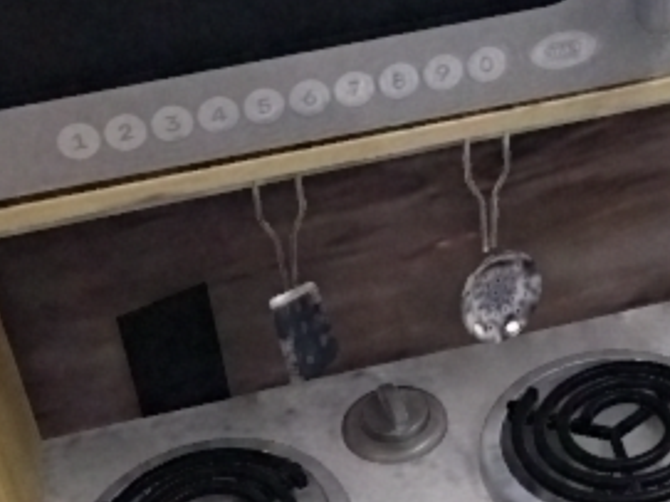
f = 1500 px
Report the depth value at the spot at pixel (70, 122). Give it in inches.
20.5 inches
How far is the hanging metal spatula at (295, 369) from the shiny perforated disc at (515, 322), in inches?
4.5 inches
I want to know how far the shiny perforated disc at (515, 322) is from the camera. Give it in inches.
29.2 inches
